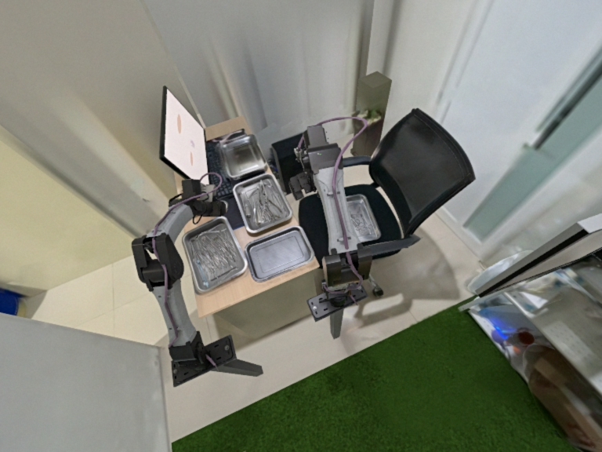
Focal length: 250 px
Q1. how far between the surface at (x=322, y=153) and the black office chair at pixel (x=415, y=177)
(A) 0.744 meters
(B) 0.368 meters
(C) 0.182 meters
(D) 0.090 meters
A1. A

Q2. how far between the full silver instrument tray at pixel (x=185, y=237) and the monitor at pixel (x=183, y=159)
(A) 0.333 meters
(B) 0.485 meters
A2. A

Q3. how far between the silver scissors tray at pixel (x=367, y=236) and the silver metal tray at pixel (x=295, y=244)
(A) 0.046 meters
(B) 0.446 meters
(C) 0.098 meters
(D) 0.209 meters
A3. B

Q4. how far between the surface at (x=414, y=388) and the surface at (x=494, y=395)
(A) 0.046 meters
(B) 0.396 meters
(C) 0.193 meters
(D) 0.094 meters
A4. B

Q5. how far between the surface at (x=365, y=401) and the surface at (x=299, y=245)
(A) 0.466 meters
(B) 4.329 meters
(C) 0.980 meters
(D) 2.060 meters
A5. C

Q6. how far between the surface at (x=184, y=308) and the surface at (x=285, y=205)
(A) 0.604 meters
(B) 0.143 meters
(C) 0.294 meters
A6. A

